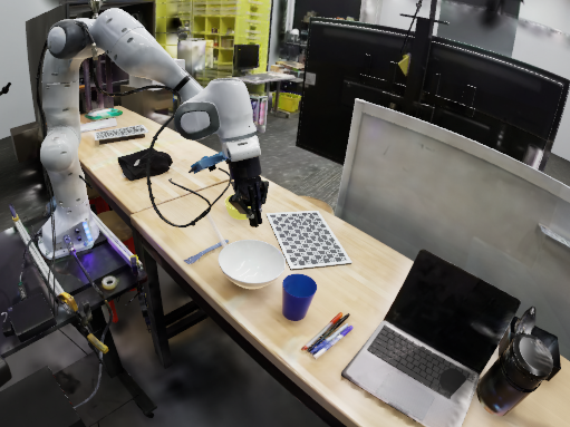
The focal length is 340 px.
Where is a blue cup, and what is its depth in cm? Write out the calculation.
Position in the image: (293, 307)
Edges: (298, 321), (299, 274)
Size in the image = √((299 - 298)² + (321 - 274)²) = 47 px
Actual size ≈ 11.6 cm
Depth = focal length × actual size / size in the image = 340 × 11.6 / 47 = 83.9 cm
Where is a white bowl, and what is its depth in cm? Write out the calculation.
Position in the image: (254, 259)
Edges: (218, 264), (285, 264)
Size in the image = 285 - 218 = 67 px
Actual size ≈ 17.6 cm
Depth = focal length × actual size / size in the image = 340 × 17.6 / 67 = 89.3 cm
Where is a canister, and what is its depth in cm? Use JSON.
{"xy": [496, 400], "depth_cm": 55.7}
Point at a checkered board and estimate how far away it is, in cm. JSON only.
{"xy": [320, 249], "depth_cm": 106.1}
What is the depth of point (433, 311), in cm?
75.2
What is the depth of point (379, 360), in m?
0.709
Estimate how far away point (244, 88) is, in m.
0.703
